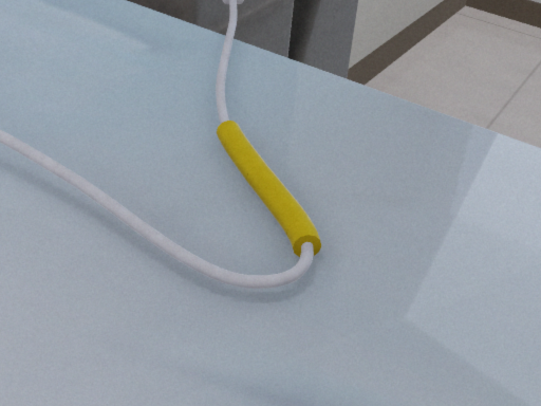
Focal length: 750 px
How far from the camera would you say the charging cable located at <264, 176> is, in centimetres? about 23.7 cm
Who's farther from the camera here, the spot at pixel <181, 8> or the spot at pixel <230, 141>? the spot at pixel <181, 8>
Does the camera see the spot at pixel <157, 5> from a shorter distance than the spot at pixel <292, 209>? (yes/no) no
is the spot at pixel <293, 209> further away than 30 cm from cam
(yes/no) no
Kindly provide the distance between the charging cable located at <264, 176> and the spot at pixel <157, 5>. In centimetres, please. about 23.2 cm
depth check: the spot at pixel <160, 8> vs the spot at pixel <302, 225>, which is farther the spot at pixel <160, 8>
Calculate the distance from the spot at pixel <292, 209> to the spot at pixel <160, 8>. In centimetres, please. about 25.0 cm
